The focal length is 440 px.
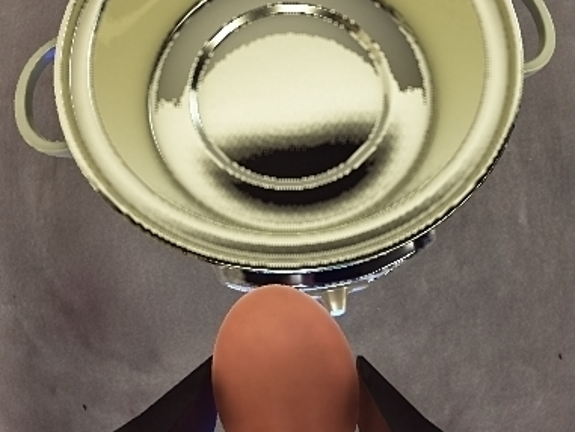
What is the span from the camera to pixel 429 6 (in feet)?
0.833

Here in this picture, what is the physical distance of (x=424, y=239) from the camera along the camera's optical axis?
0.204 m

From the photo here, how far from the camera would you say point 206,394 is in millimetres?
114

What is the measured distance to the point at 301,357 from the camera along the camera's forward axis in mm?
106

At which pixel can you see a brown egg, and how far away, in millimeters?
[289, 388], 103 millimeters

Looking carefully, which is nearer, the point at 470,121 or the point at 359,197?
the point at 470,121

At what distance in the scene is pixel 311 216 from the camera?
277mm

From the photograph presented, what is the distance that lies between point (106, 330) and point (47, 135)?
6.76 inches

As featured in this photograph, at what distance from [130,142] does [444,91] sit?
0.640ft

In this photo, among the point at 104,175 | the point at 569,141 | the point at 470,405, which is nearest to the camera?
the point at 104,175

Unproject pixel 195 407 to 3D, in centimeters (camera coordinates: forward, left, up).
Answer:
(10.6, 2.5, -4.9)

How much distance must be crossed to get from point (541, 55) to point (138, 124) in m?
0.244

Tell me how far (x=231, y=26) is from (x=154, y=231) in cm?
18.1

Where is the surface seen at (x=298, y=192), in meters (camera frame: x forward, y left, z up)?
(0.279, -0.007, 0.015)

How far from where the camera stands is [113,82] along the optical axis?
0.237m

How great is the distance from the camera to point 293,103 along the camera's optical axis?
0.288 meters

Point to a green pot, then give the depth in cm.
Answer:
(204, 53), 29.3 cm

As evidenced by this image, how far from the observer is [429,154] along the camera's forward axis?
0.852 feet

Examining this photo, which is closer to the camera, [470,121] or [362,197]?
[470,121]
